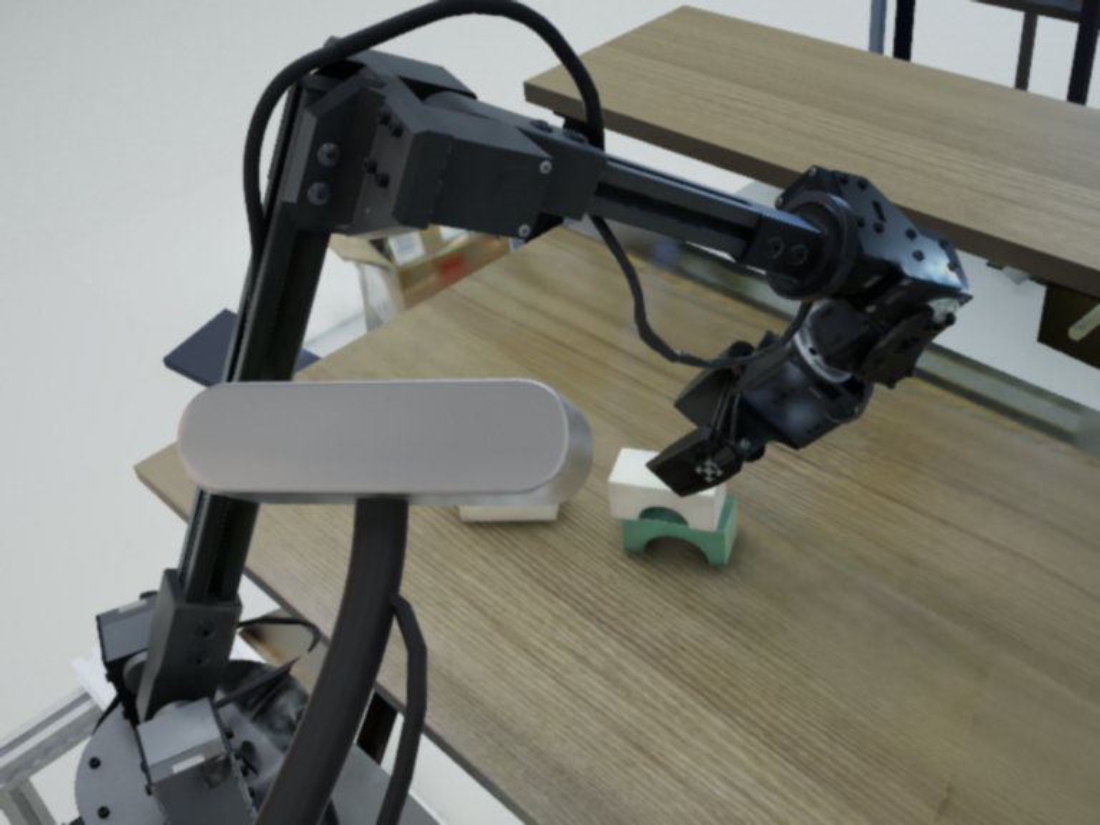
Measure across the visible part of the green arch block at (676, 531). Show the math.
True size ≈ 6.6 cm
Edge pixels: (621, 531), (735, 531)
Apparent size = 735 - 621 = 114 px
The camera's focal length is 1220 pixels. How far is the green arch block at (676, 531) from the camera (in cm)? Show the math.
Depth = focal length · true size / apparent size = 1220 · 6.6 / 114 = 70.6 cm
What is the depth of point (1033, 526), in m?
0.705
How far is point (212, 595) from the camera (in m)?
0.478
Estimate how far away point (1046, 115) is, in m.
0.810
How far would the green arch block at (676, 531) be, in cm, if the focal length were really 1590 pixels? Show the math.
Depth = focal length · true size / apparent size = 1590 · 6.6 / 114 = 92.1 cm
